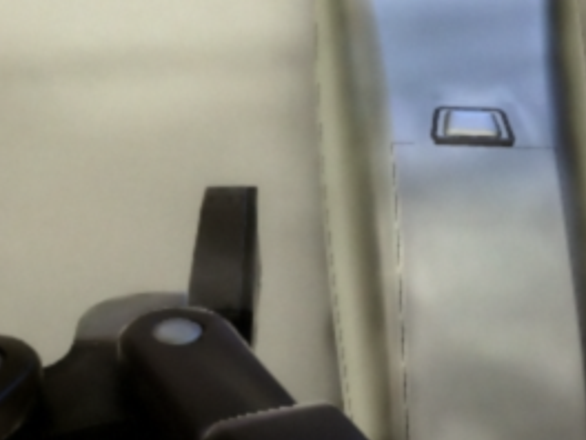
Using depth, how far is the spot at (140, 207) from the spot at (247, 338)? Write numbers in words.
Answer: seventy-nine millimetres
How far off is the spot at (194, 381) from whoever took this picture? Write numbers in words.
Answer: one hundred eleven millimetres
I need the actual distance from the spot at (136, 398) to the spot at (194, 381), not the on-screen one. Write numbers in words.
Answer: eight millimetres
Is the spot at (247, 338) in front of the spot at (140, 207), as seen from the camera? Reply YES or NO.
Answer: YES
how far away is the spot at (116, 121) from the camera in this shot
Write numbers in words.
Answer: two hundred twelve millimetres
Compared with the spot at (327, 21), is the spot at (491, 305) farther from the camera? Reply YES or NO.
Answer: NO
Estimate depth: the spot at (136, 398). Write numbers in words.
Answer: one hundred sixteen millimetres
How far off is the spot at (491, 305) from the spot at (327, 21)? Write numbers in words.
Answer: sixty-two millimetres
